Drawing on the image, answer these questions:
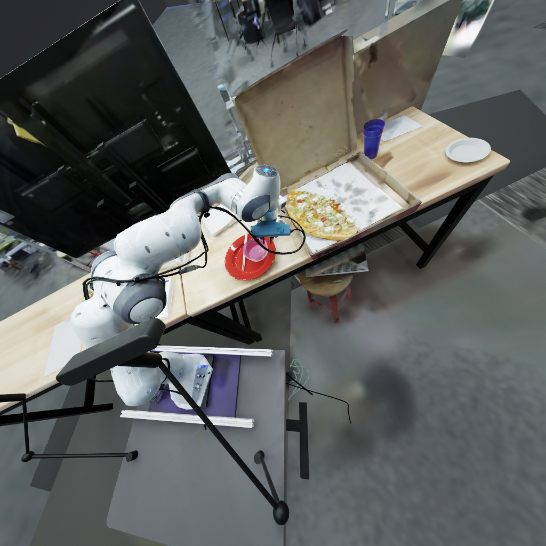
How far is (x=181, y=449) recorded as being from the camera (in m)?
0.85

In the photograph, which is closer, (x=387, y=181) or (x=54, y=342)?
(x=387, y=181)

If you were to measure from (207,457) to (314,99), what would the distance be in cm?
153.6

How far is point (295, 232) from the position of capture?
0.99 meters

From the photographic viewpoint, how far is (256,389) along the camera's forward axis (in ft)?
2.85

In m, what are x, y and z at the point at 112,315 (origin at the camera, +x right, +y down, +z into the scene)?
(-0.370, 0.098, 0.475)

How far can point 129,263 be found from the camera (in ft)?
1.45

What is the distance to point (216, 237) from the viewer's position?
112.7 cm

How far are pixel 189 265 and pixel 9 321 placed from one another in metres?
1.35

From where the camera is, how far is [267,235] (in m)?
0.72

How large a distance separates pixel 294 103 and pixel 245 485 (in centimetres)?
149.9

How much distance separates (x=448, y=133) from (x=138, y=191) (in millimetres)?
1794

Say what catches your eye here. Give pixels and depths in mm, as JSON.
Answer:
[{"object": "red plate", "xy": [230, 263], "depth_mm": 996}, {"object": "stool", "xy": [319, 288], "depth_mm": 1160}, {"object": "cardboard pizza box", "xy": [294, 101], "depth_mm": 868}, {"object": "white rectangular sheet", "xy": [397, 129], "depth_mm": 1083}]

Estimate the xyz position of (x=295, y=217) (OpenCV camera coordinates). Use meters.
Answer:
(0.107, -0.267, 0.995)

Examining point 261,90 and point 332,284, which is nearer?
point 261,90

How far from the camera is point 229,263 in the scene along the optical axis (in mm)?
996

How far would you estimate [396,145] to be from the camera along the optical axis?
1040 mm

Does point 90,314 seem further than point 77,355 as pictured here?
Yes
